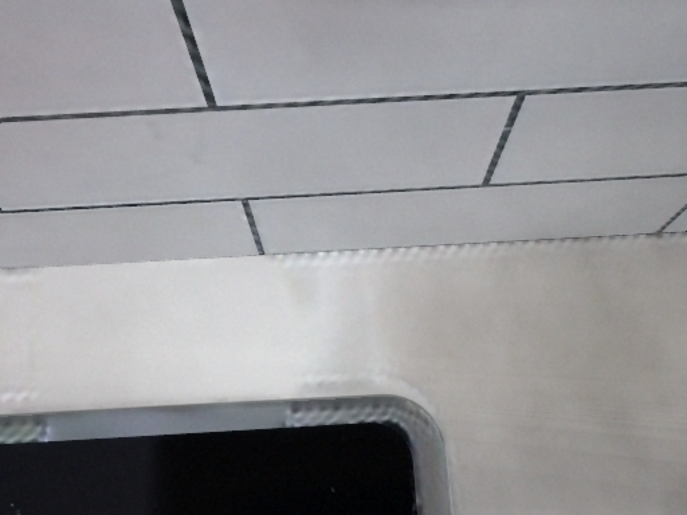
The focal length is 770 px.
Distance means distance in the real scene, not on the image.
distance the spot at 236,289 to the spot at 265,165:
5.3 centimeters
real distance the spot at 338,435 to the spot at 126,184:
7.3 centimeters
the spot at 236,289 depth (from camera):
19.0 centimeters
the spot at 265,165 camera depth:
14.4 centimeters
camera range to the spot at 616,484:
17.5 centimeters
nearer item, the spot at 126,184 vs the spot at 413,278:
The spot at 126,184
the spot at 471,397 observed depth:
18.1 centimeters
